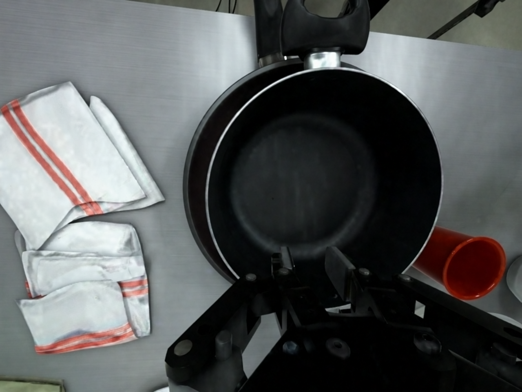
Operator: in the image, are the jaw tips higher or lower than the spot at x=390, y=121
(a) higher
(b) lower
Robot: b
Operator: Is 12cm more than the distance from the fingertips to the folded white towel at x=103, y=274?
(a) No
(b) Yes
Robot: a
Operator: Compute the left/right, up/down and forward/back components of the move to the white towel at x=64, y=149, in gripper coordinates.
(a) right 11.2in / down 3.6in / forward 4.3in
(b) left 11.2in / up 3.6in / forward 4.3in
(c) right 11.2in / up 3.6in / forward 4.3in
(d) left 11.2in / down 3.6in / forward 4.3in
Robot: b
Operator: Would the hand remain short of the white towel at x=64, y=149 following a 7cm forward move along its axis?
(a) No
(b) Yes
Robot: b
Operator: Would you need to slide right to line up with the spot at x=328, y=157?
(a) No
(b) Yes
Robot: b
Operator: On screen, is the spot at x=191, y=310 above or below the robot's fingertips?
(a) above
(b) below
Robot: b
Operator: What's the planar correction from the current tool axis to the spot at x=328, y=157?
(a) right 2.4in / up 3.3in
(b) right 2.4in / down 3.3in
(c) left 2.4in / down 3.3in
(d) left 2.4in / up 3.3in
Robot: a
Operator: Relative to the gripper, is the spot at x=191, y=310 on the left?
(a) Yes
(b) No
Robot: a
